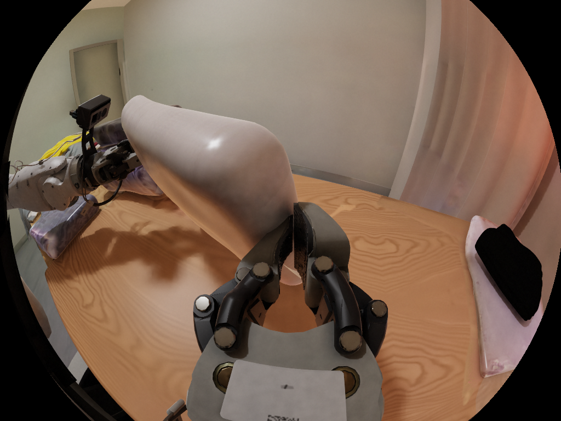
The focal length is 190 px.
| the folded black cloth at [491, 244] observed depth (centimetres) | 21.9 |
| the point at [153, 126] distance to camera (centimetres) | 10.7 |
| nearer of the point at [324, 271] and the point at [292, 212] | point at [324, 271] |
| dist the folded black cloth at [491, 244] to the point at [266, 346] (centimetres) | 45.4 |
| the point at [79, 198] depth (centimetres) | 33.0 |
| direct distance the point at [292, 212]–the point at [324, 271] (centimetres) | 5.2 |
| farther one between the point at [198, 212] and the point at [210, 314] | point at [198, 212] |
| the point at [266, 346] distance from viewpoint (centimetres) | 5.8 |
